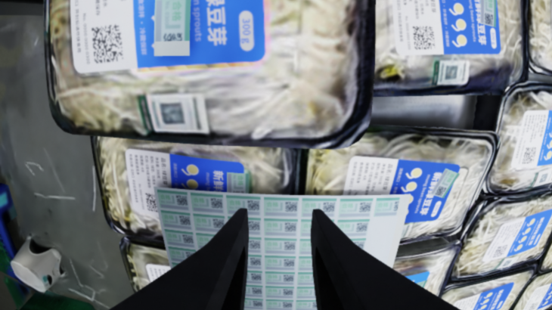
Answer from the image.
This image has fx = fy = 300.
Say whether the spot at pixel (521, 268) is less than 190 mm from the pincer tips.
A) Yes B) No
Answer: B
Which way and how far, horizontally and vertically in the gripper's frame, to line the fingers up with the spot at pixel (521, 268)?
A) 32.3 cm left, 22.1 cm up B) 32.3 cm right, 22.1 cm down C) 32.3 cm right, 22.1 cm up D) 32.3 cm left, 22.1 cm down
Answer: B
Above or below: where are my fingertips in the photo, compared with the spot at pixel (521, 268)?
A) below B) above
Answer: B
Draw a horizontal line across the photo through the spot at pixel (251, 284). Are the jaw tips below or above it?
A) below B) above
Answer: B
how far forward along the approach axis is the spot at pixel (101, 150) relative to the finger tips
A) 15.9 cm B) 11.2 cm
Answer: B
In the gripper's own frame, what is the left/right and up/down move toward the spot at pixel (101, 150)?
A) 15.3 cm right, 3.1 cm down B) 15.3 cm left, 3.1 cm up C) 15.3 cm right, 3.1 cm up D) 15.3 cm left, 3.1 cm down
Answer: D
